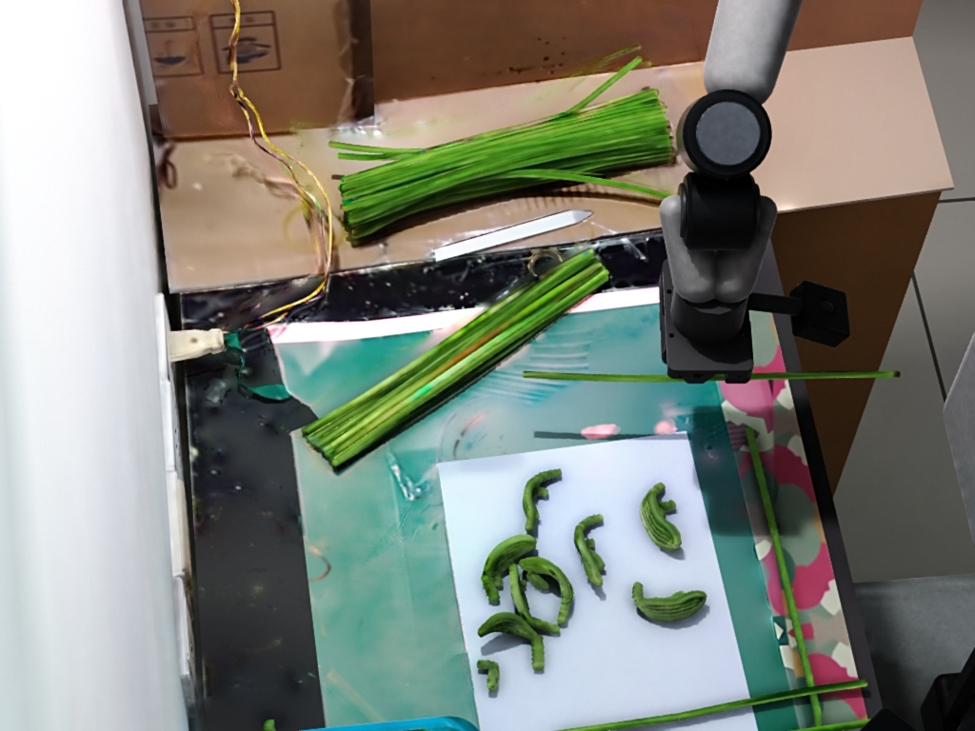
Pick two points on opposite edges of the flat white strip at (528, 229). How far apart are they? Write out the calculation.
Physical size ~ 14.6 cm
Opposite edges: (435, 255), (590, 212)
Size in pixels = sqrt((590 - 435)**2 + (255 - 212)**2) = 161 px
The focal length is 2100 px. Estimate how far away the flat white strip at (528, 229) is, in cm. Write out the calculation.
Distance = focal length * physical size / size in pixels = 2100 * 14.6 / 161 = 190.4 cm
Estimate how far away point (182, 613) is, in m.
1.605
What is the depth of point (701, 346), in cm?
160.9
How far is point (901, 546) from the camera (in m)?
2.533
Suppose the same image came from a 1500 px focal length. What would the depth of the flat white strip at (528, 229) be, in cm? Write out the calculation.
Distance = focal length * physical size / size in pixels = 1500 * 14.6 / 161 = 136.0 cm
